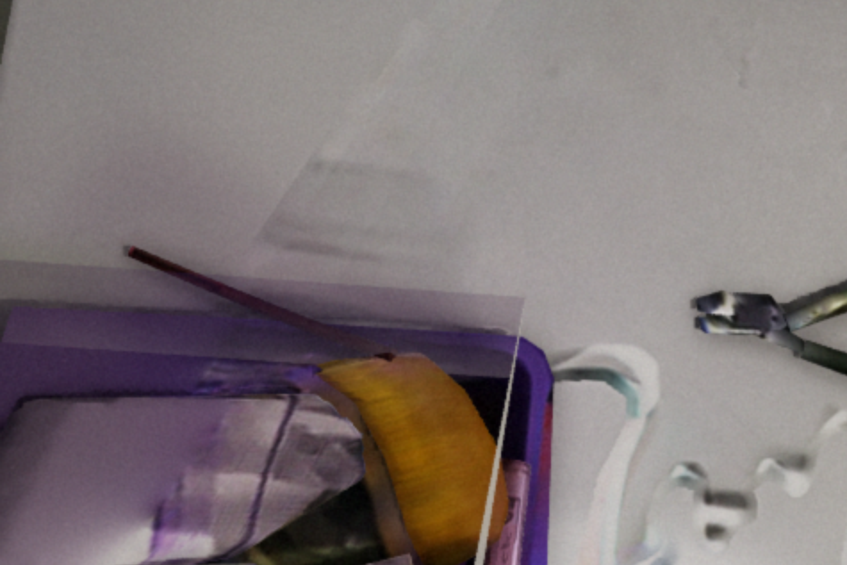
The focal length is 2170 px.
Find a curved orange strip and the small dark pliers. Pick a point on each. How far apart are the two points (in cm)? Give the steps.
Curved orange strip: at (444, 480), depth ≈ 82.3 cm
Small dark pliers: at (749, 307), depth ≈ 87.3 cm
Offset in the image plane ≈ 13.7 cm
Depth offset = 87.3 - 82.3 = 5.0 cm
Total distance = √(offset in the image plane² + depth offset²) = √(13.7² + 5.0²) = 14.6 cm
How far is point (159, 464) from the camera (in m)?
0.819
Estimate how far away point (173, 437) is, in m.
0.822
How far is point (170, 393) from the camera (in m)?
0.842
